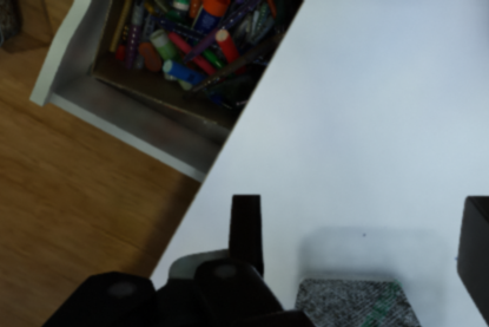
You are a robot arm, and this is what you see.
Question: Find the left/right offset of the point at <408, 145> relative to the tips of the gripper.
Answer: Right by 7.7 centimeters.

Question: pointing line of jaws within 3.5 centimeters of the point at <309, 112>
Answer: No.

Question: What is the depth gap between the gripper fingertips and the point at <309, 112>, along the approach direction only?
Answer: ~27.4 centimeters.

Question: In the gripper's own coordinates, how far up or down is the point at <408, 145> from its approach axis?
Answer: Down by 6.6 centimeters.

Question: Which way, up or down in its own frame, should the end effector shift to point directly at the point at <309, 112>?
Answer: Down.

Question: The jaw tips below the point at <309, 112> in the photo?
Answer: Yes.

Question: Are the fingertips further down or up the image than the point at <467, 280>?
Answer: Up.

